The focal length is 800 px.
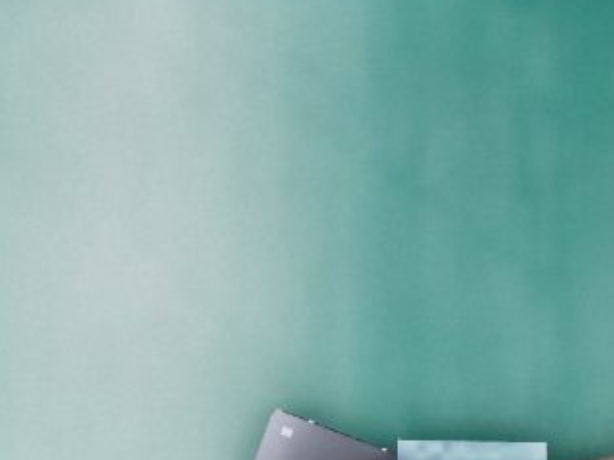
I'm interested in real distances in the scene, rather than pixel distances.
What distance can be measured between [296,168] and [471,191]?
3.8 centimetres

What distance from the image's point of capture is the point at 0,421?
167 mm

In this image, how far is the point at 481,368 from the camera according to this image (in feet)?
0.541

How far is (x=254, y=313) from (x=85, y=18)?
76 mm

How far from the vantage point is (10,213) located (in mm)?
174

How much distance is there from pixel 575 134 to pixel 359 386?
0.237 ft

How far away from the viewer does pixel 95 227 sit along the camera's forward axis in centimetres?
17.3

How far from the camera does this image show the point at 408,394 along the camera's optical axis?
0.540 ft

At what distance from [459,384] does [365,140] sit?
5.5 cm

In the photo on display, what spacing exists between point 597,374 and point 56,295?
11.2cm

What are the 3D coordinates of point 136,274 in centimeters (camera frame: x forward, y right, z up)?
(17.1, -3.5, -0.9)

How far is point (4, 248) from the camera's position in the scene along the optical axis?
17.2cm

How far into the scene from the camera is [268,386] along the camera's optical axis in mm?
166

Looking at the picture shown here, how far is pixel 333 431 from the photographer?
159 millimetres

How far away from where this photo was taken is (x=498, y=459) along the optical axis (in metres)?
0.151

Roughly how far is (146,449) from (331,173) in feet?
0.219

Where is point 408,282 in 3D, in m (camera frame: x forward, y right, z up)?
(0.168, 0.021, -0.011)

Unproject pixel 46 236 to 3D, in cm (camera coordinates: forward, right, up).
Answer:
(17.3, -5.4, -0.1)
